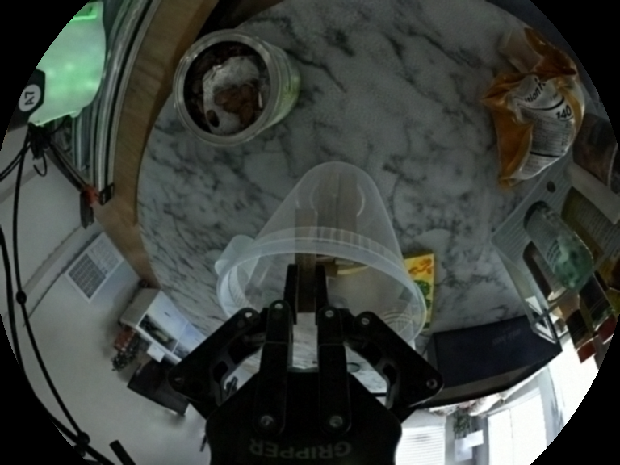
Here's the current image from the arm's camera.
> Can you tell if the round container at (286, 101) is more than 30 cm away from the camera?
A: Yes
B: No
B
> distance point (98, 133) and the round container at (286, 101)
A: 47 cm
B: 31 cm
B
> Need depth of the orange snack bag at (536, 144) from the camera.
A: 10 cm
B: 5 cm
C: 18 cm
A
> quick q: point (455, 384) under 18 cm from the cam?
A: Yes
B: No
B
